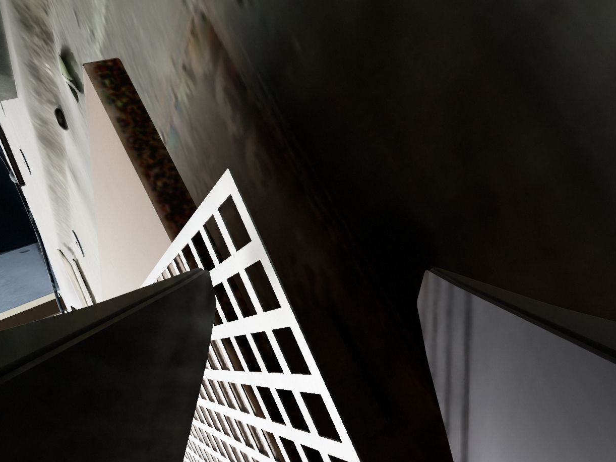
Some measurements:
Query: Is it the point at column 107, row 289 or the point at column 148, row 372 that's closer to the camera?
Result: point at column 148, row 372
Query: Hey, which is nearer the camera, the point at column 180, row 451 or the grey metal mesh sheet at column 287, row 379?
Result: point at column 180, row 451
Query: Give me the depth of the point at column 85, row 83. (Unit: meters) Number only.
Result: 0.162
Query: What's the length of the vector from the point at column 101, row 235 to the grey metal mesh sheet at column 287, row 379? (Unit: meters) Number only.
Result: 0.211
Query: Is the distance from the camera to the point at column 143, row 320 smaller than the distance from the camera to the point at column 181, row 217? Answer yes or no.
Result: yes
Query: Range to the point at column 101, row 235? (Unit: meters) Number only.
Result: 0.274
